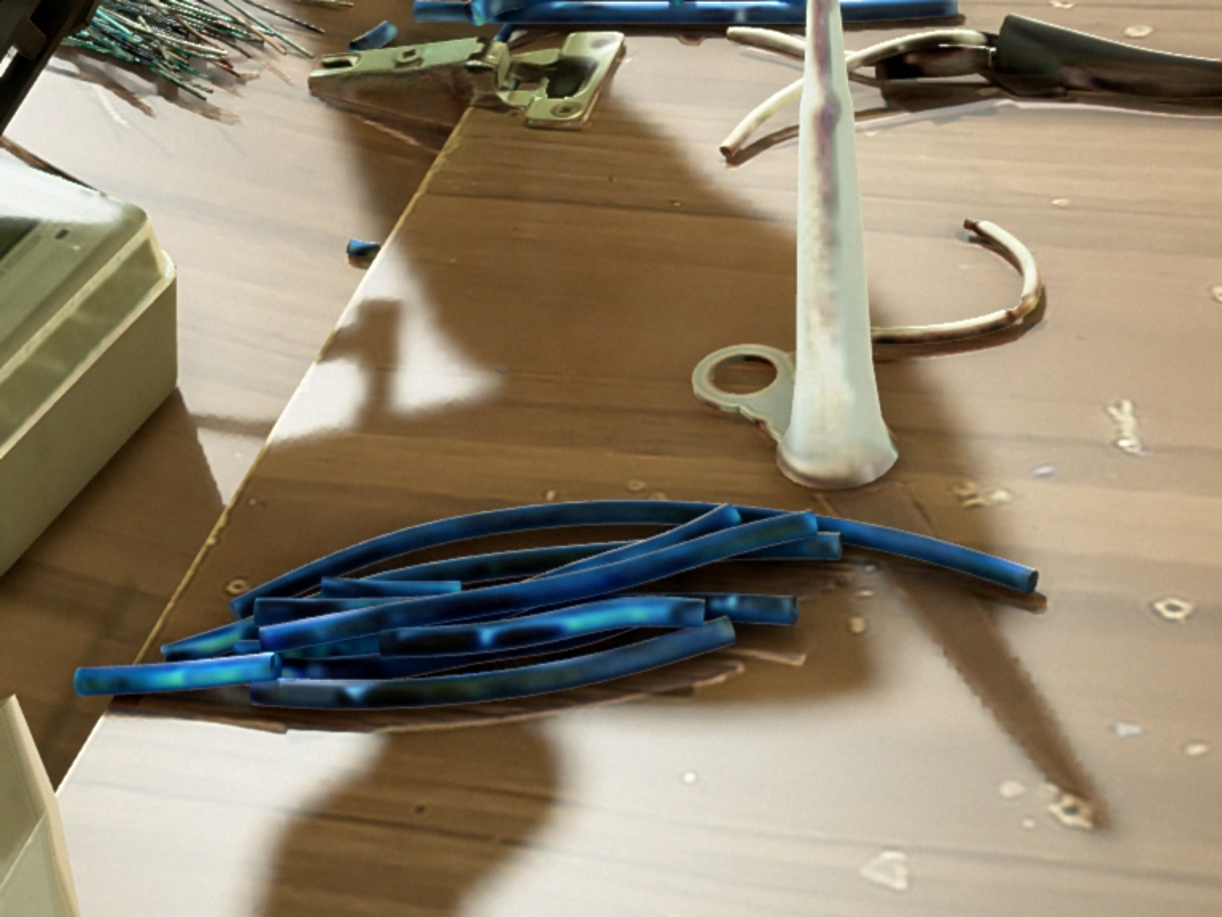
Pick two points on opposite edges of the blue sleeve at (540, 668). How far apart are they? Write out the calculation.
Real size ≈ 9.2 cm
Opposite edges: (265, 706), (736, 641)
Size in the image = √((736 - 265)² + (706 - 641)²) = 475 px
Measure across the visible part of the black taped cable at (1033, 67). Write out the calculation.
Real size ≈ 2.0 cm
Opposite edges: (1030, 98), (1039, 20)
Size in the image = √((1039 - 1030)² + (98 - 20)²) = 79 px
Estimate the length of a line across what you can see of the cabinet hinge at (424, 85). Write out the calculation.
Real size ≈ 7.9 cm
Opposite edges: (313, 90), (607, 77)
Size in the image = √((607 - 313)² + (90 - 77)²) = 294 px
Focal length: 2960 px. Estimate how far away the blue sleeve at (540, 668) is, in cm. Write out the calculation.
Distance = focal length × real size / size in the image = 2960 × 9.2 / 475 = 57.3 cm
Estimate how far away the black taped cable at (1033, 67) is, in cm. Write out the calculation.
Distance = focal length × real size / size in the image = 2960 × 2.0 / 79 = 74.9 cm
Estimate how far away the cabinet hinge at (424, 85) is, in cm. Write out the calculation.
Distance = focal length × real size / size in the image = 2960 × 7.9 / 294 = 79.5 cm
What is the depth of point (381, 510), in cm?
62.3
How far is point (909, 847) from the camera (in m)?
0.526
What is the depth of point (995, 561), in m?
0.577
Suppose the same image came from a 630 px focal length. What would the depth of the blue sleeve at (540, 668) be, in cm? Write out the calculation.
Distance = focal length × real size / size in the image = 630 × 9.2 / 475 = 12.2 cm
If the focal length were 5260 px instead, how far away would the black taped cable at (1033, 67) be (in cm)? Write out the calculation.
Distance = focal length × real size / size in the image = 5260 × 2.0 / 79 = 133.2 cm
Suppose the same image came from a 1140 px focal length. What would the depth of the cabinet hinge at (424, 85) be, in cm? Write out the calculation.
Distance = focal length × real size / size in the image = 1140 × 7.9 / 294 = 30.6 cm
